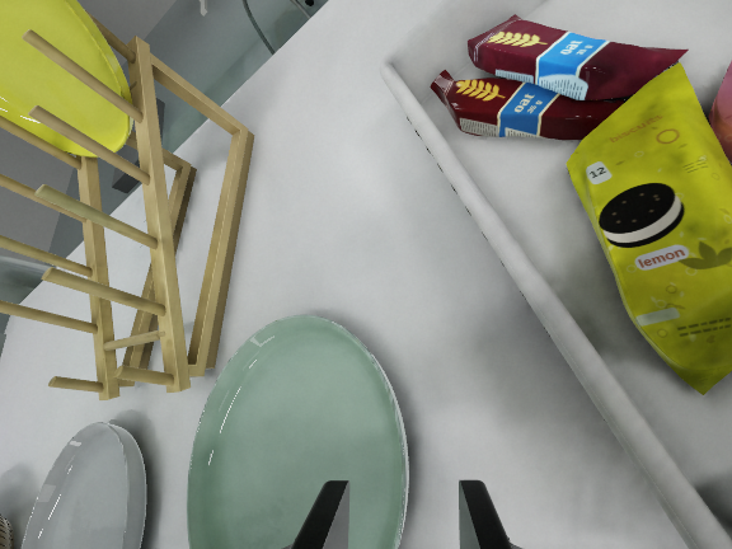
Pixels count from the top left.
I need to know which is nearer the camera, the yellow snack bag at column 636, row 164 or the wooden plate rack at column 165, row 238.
yellow snack bag
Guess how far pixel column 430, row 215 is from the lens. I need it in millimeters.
207
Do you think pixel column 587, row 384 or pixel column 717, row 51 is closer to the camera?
pixel column 587, row 384
